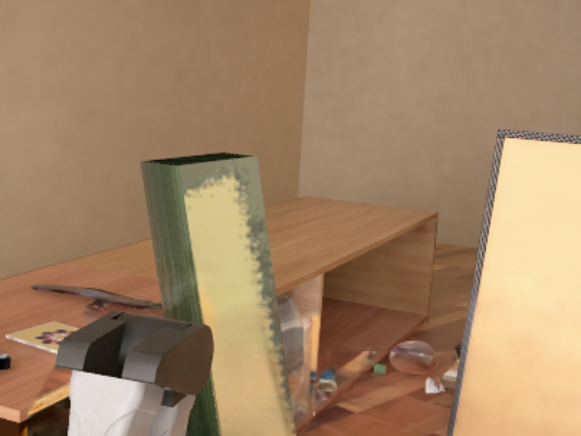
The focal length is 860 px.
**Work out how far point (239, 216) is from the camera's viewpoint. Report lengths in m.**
~1.31 metres

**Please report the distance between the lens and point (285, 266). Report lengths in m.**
~1.74 metres

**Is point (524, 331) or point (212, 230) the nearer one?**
Point (212, 230)

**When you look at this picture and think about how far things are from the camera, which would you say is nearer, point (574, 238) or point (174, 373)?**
Point (174, 373)

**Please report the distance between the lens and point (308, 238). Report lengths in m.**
~2.06 metres

